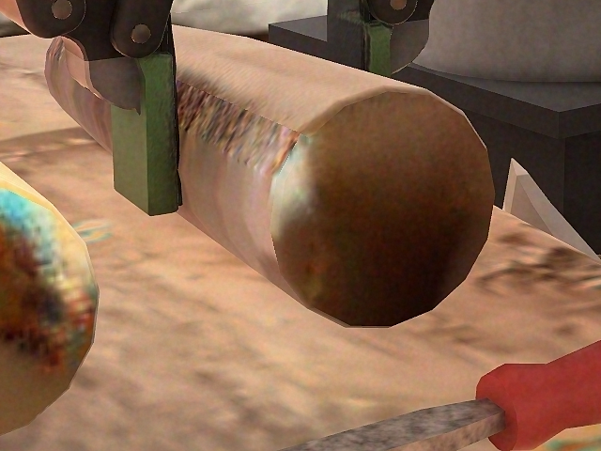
Q1. Out of the point at column 116, row 37 and the point at column 363, row 430, which one is the farther away? Answer in a sentence.
A1. The point at column 116, row 37 is the more distant one.

Q2. What is the depth value of the pinkish-brown handle seen at column 356, row 240? No need to be exact. Tell me briefly.
A2. Somewhere near 13 inches.

Q3. What's the distance to the point at column 561, row 104 from the camera position? No need to be exact. Tell me briefly.
A3. Estimated at 27 inches.

Q4. Find the depth of the point at column 76, row 447. No need to be exact. Answer in a sentence.
A4. The point at column 76, row 447 sits about 11 inches away.

Q5. Is the point at column 152, row 341 set back farther from the camera than the point at column 412, row 25? (yes/no)
A5. no

